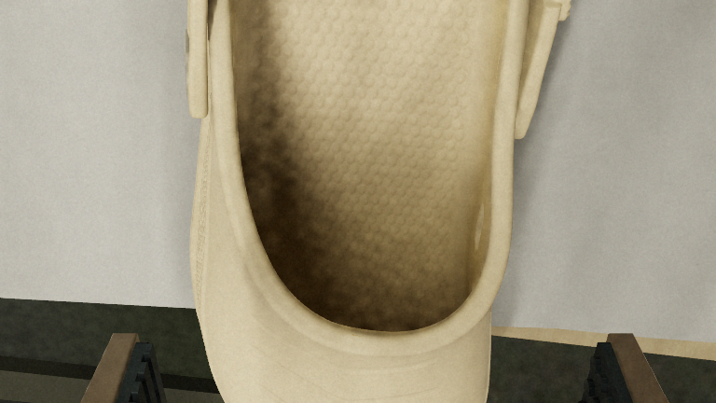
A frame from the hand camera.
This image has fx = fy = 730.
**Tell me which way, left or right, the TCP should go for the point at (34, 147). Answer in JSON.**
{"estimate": "left"}

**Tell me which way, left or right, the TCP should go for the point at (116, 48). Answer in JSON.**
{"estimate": "left"}

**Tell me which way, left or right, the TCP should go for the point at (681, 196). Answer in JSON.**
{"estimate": "right"}

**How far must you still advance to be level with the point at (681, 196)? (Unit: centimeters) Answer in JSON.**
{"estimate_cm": 11.7}

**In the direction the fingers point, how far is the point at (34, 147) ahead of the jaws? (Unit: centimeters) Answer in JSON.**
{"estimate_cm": 11.8}

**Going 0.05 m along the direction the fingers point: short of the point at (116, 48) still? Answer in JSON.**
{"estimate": true}

